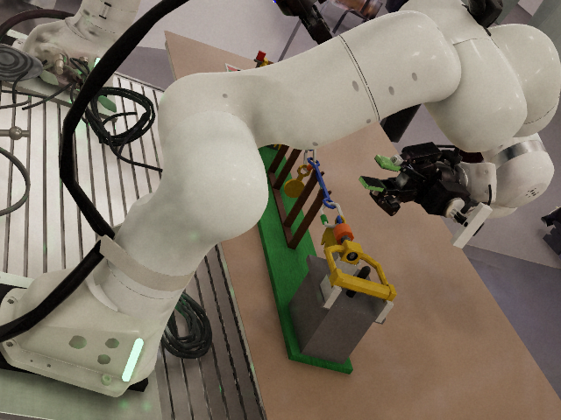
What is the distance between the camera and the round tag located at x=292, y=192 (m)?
1.40 meters
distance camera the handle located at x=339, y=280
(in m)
1.06 meters
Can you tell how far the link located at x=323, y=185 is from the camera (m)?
1.28 meters
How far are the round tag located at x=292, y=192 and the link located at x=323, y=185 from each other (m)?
0.12 meters
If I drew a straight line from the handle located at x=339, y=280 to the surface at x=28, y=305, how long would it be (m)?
0.40 meters
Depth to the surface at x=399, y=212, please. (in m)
1.67 meters
